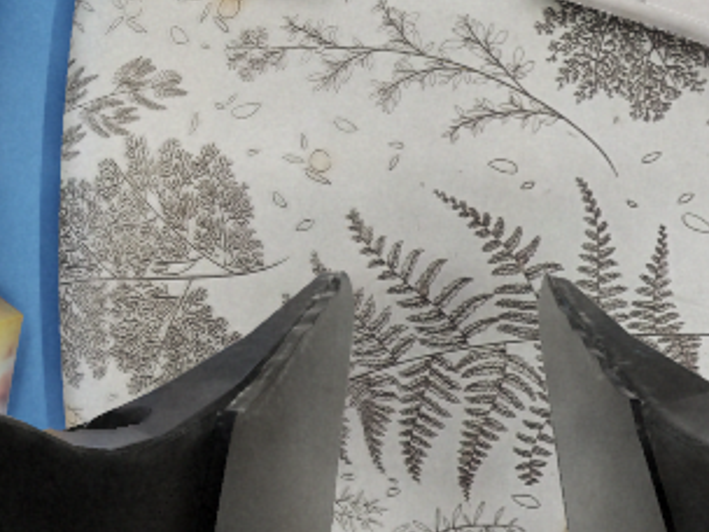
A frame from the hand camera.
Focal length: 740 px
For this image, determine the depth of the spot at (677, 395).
8.1 centimeters
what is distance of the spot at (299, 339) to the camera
10.8 centimeters
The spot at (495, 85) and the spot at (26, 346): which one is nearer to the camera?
The spot at (495, 85)
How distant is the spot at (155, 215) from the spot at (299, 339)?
16.9 centimeters
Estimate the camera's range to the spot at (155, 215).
26.1 centimeters
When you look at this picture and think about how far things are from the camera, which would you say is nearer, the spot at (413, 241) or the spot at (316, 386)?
The spot at (316, 386)
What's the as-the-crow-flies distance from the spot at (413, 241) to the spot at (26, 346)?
16.5 centimeters
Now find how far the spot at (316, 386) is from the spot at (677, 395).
5.8 centimeters
